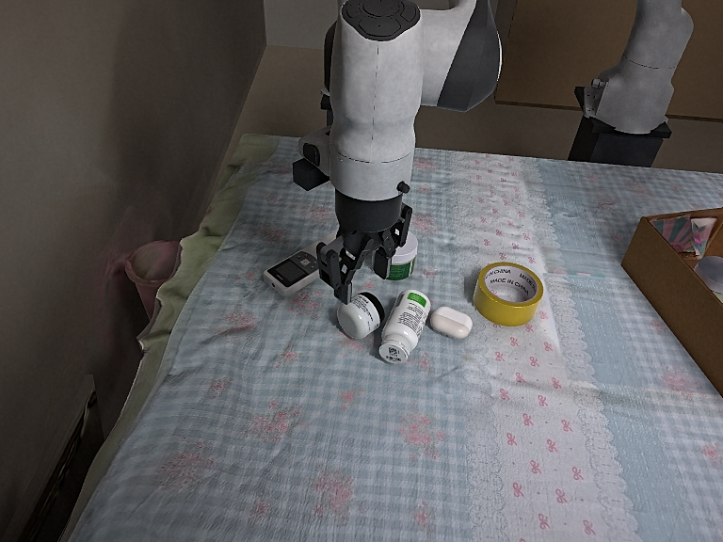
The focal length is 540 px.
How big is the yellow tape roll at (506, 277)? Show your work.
Actual size ≈ 8.9 cm
Edge pixels: (476, 285), (539, 302)
Size in pixels = √((539 − 476)² + (302 − 285)²) = 65 px
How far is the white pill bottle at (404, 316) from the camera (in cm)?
71.5
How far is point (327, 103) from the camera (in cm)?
122.5
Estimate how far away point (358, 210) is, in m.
0.578
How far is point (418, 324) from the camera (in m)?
0.721
